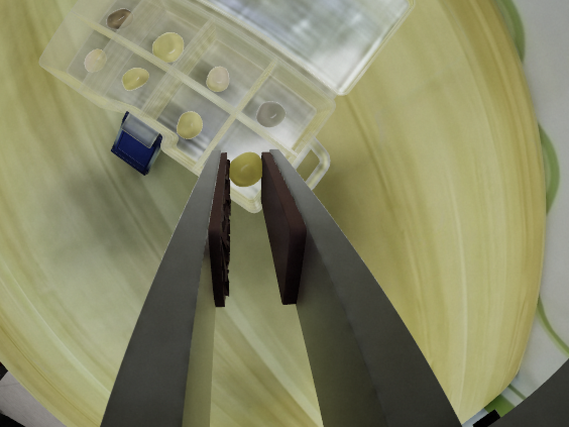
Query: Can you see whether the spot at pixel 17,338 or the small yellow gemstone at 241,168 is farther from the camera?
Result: the spot at pixel 17,338
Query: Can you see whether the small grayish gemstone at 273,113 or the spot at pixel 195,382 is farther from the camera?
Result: the small grayish gemstone at 273,113
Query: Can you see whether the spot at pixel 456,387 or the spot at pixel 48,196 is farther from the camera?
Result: the spot at pixel 456,387
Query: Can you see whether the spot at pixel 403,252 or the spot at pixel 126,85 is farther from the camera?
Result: the spot at pixel 403,252
